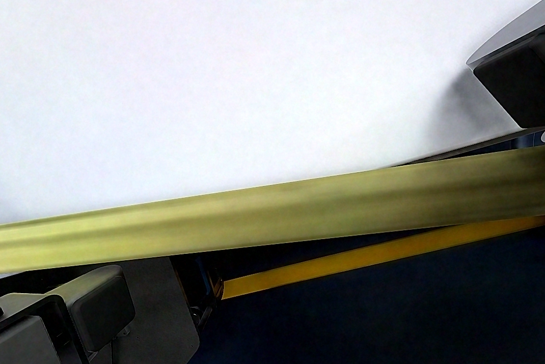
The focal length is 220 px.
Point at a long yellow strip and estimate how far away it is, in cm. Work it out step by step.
Position in the image: (63, 236)
Edges: (263, 186), (270, 244)
Span in the image = sqrt((270 - 263)^2 + (244 - 186)^2) = 58 px
True span ≈ 2.3 cm
Depth = focal length * true span / span in the image = 220 * 2.3 / 58 = 8.7 cm
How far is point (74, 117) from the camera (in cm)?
8.3
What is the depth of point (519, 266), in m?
0.885
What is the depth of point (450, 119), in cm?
7.2
